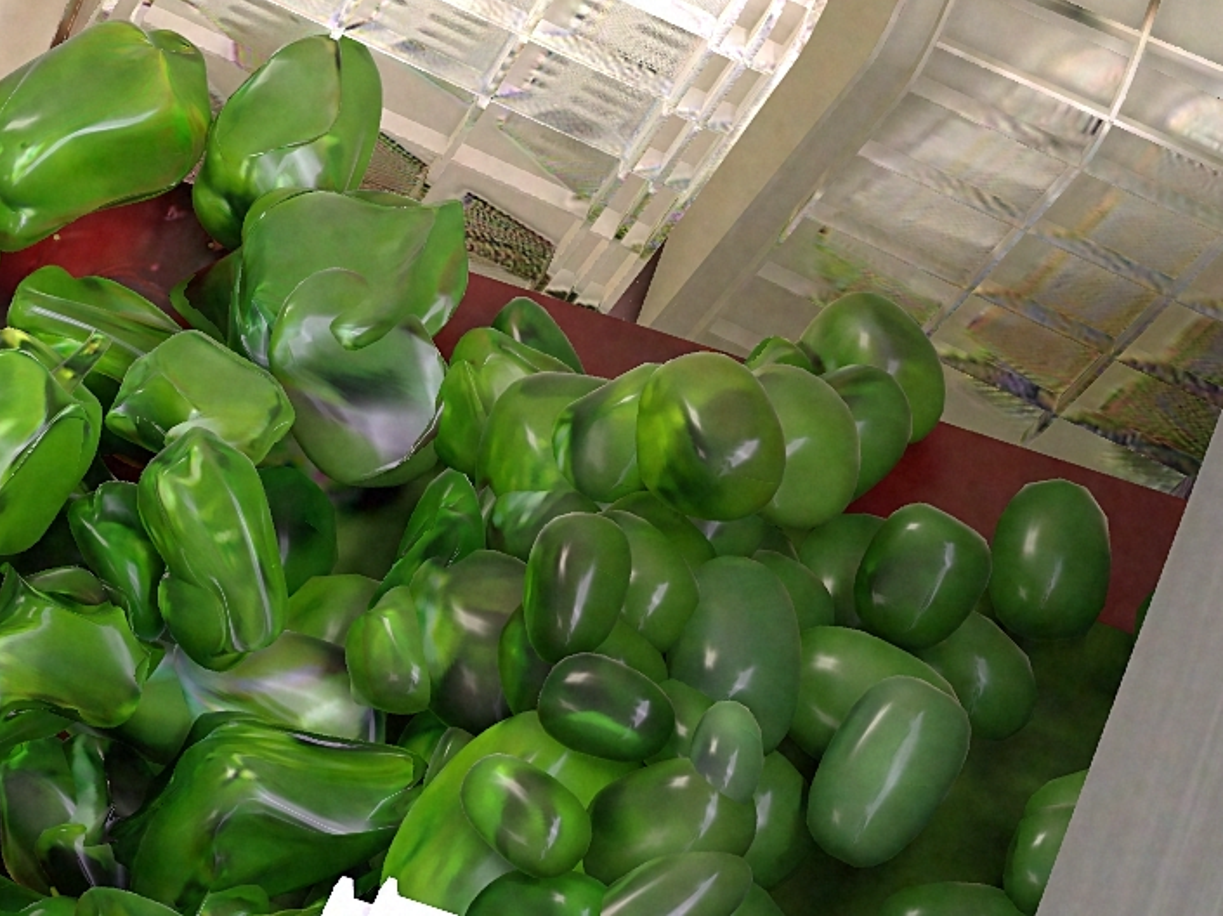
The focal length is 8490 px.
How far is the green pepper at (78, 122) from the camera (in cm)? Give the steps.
Actual size ≈ 7.8 cm
Edge pixels: (50, 50), (112, 207)
Size in pixels = sqrt((112 - 50)^2 + (207 - 50)^2) = 169 px
Distance from the camera = focal length * actual size / size in pixels = 8490 * 7.8 / 169 = 391.8 cm
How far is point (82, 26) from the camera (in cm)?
411.6
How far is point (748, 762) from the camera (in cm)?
357.5
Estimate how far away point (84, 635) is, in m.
3.712
